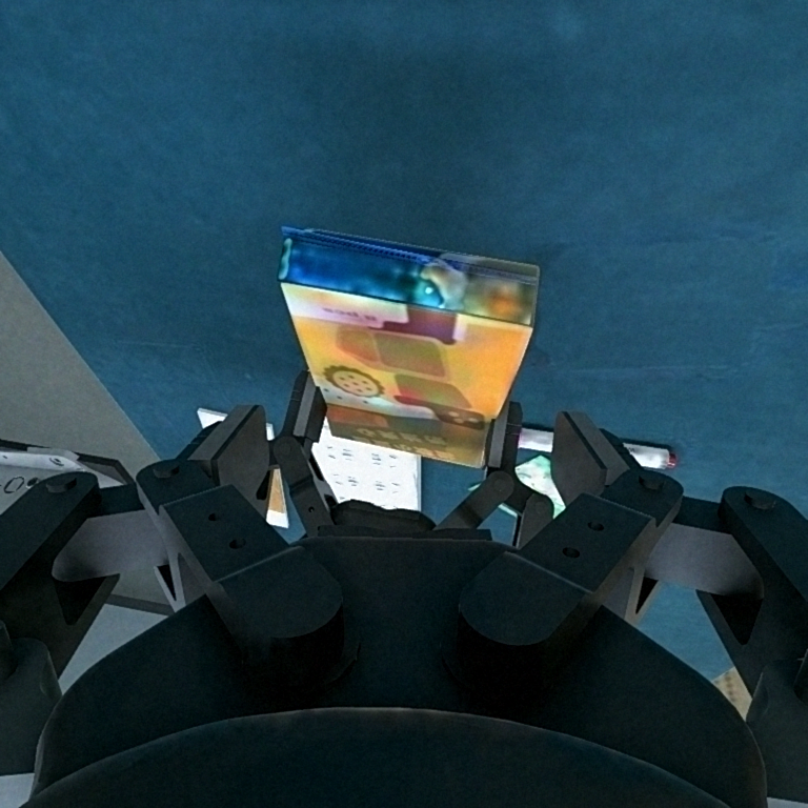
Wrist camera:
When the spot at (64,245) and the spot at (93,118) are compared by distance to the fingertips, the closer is the spot at (93,118).
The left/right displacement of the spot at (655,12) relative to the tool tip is nine centimetres to the right.
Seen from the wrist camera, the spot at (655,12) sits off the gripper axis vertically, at thirteen centimetres up.
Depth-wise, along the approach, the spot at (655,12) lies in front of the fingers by nine centimetres.
